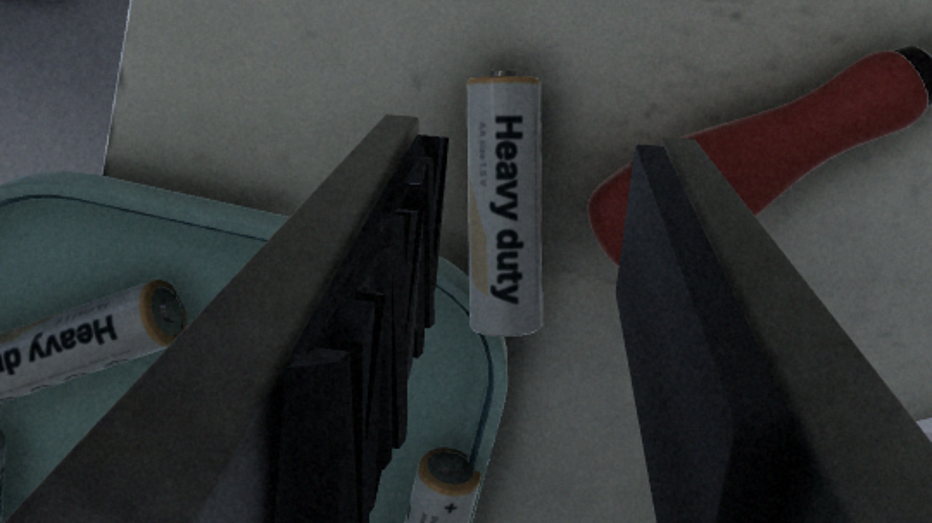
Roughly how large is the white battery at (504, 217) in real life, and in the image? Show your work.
Real size ≈ 5.0 cm
Endpoints: (504, 69), (504, 336)
Size in pixels = 336 − 69 = 267 px
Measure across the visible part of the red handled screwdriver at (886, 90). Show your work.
Real size ≈ 1.6 cm
Endpoints: (870, 53), (904, 129)
Size in pixels = √((904 − 870)² + (129 − 53)²) = 83 px
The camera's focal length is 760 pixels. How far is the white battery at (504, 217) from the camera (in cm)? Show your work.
Depth = focal length × real size / size in pixels = 760 × 5.0 / 267 = 14.2 cm
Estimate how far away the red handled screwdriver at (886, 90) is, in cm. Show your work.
Depth = focal length × real size / size in pixels = 760 × 1.6 / 83 = 14.7 cm
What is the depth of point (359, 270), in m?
0.051
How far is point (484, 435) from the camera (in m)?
0.167
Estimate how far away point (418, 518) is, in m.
0.165
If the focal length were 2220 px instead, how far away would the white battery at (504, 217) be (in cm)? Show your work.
Depth = focal length × real size / size in pixels = 2220 × 5.0 / 267 = 41.6 cm
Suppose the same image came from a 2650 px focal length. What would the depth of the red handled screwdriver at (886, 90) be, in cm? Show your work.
Depth = focal length × real size / size in pixels = 2650 × 1.6 / 83 = 51.1 cm
